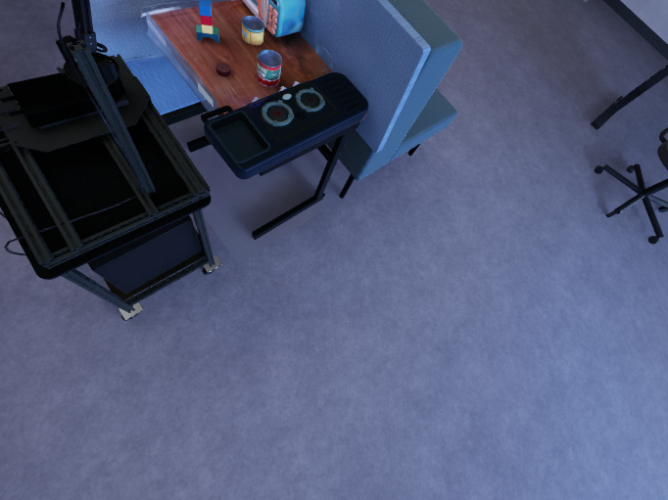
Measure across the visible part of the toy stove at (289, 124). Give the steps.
Actual size ≈ 18.5 cm
Edges: (274, 93), (302, 150)
Size in pixels = √((302 − 274)² + (150 − 93)²) = 64 px
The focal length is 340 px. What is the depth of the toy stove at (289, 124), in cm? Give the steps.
Distance from the camera = focal length × actual size ÷ size in pixels = 340 × 18.5 ÷ 64 = 98.3 cm
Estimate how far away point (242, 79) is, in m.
1.02
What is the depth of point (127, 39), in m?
1.17
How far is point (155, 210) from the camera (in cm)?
77.4
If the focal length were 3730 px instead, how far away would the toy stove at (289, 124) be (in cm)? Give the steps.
Distance from the camera = focal length × actual size ÷ size in pixels = 3730 × 18.5 ÷ 64 = 1078.2 cm
